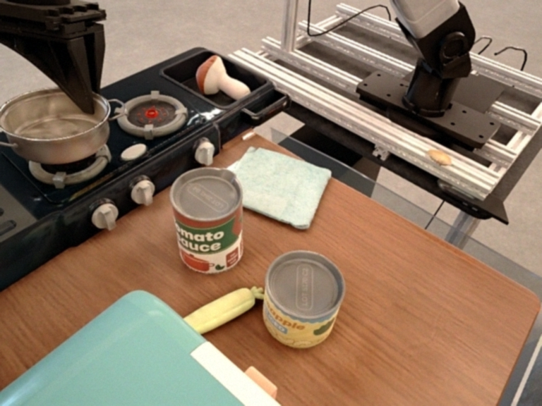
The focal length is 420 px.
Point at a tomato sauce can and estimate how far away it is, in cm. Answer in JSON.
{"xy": [207, 229], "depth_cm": 36.5}
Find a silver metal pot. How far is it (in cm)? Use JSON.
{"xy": [56, 137], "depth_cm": 42.2}
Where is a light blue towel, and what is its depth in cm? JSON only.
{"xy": [293, 195], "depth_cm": 48.5}
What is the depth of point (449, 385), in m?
0.354
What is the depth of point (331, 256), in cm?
44.0
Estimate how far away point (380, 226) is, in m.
0.472
